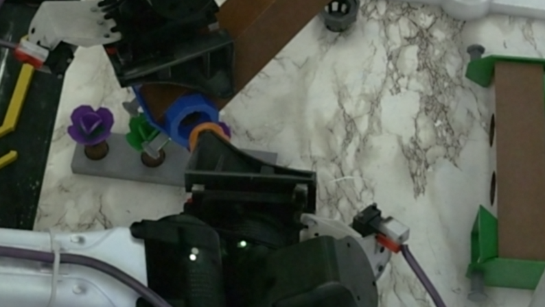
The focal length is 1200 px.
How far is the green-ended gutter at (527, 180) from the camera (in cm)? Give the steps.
True size ~ 24.0 cm
Edge pixels: (527, 57), (527, 289)
Size in the image = 289 - 57 = 232 px
Depth = focal length * true size / size in the image = 1200 * 24.0 / 232 = 124.1 cm
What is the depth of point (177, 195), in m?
1.208
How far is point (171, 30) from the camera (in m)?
0.994
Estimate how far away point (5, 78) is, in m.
1.281
